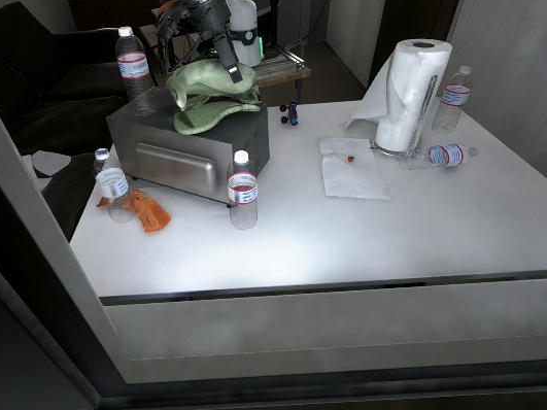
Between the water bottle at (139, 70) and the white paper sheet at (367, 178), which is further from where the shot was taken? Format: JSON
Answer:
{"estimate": "white paper sheet"}
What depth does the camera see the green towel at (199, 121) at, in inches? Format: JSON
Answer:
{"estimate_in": 28.9}
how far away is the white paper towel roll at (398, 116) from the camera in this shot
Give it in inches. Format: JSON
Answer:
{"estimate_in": 37.7}
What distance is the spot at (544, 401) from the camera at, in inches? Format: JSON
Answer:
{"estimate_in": 50.6}
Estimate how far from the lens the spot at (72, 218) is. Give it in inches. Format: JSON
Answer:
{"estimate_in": 52.5}
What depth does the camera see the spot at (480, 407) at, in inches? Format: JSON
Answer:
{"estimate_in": 49.3}
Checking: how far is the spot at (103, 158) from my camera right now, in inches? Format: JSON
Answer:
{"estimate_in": 26.6}
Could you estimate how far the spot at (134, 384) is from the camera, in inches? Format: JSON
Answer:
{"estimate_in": 18.0}
